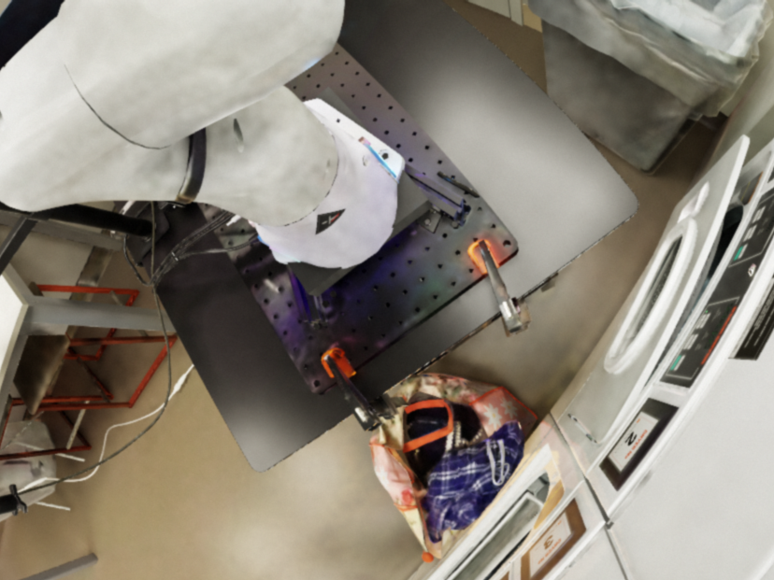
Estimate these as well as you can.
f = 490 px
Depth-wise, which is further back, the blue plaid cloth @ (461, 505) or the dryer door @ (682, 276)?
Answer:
That would be the blue plaid cloth.
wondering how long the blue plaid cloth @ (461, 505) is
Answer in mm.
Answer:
397 mm or so.
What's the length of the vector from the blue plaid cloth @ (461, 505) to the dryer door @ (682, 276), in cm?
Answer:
roughly 84.2 cm
